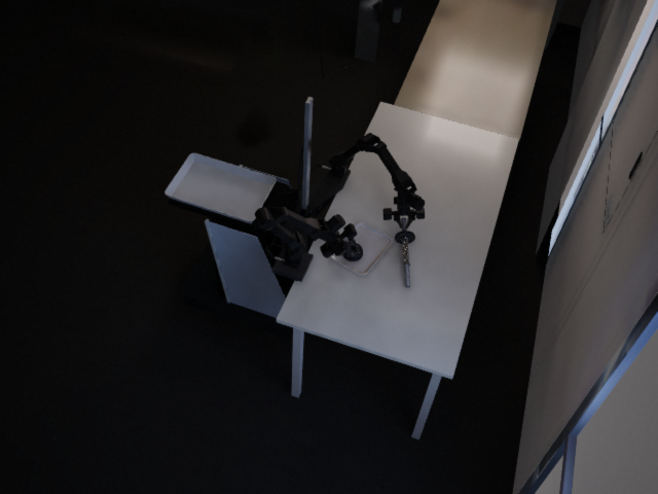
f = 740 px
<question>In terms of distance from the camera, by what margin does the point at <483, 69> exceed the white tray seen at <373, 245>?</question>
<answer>The point at <483, 69> sits 0.84 meters further back.</answer>
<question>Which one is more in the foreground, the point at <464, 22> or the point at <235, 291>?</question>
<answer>The point at <235, 291>, it seems.</answer>
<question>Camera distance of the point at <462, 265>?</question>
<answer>About 3.34 meters.</answer>
